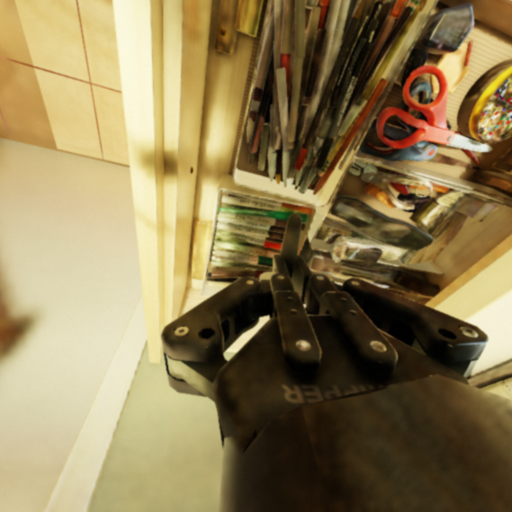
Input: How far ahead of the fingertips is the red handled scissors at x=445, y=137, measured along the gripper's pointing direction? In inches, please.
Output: About 6.1 inches
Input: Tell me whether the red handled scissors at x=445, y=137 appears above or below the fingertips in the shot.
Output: Above
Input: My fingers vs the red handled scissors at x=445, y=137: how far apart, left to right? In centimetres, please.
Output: Right 22.9 centimetres
